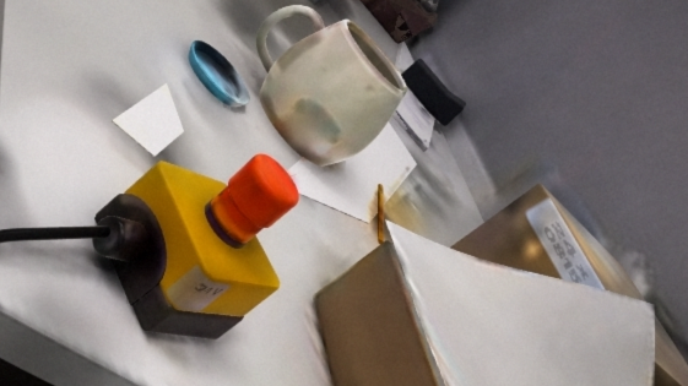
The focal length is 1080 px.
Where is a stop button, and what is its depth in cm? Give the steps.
Position in the image: (195, 261)
Edge pixels: (127, 299), (285, 171)
Size in the image = sqrt((285 - 127)**2 + (299 - 171)**2) = 203 px
True size ~ 11.8 cm
Depth = focal length * true size / size in the image = 1080 * 11.8 / 203 = 62.8 cm
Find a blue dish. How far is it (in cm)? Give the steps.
Position in the image: (211, 69)
Edge pixels: (190, 47), (247, 104)
Size in the image = sqrt((247 - 190)**2 + (104 - 47)**2) = 81 px
True size ~ 7.1 cm
Depth = focal length * true size / size in the image = 1080 * 7.1 / 81 = 94.7 cm
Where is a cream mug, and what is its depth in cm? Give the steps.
Position in the image: (320, 82)
Edge pixels: (261, 23), (376, 137)
Size in the image = sqrt((376 - 261)**2 + (137 - 23)**2) = 162 px
True size ~ 15.4 cm
Depth = focal length * true size / size in the image = 1080 * 15.4 / 162 = 102.7 cm
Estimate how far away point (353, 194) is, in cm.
104.6
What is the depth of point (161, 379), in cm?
59.1
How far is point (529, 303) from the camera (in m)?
0.809
